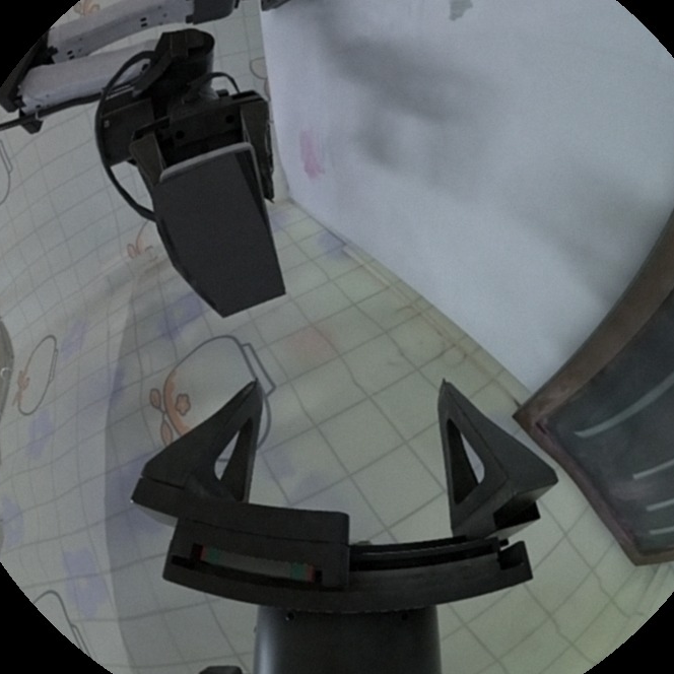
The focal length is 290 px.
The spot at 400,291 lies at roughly 425 mm from the camera.
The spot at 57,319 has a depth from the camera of 493 mm.
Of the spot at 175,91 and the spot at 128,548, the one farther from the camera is the spot at 128,548.
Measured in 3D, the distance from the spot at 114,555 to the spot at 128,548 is 31 mm.
